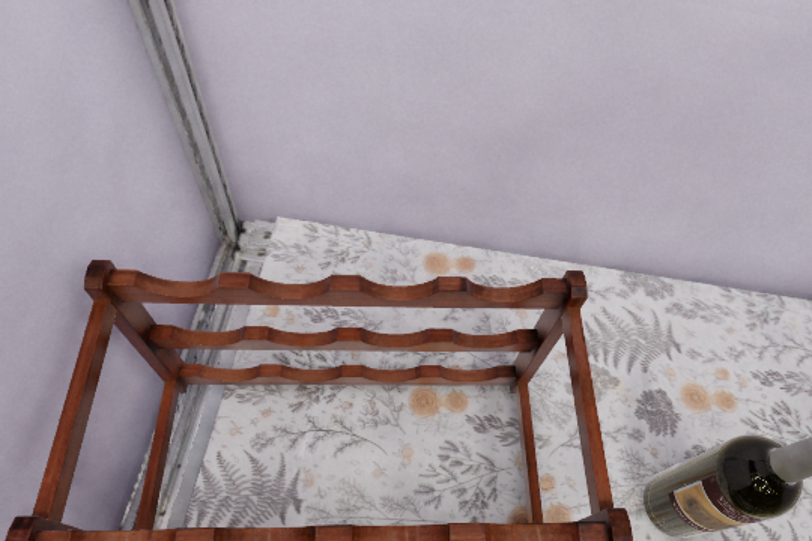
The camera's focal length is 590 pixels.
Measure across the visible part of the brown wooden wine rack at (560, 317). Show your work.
Physical size ≈ 43.1 cm
Edges: (64, 400), (595, 400)
Apparent size = 595 - 64 = 531 px
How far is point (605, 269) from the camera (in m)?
0.87
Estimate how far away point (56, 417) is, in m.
0.54
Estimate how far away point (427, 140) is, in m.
0.71
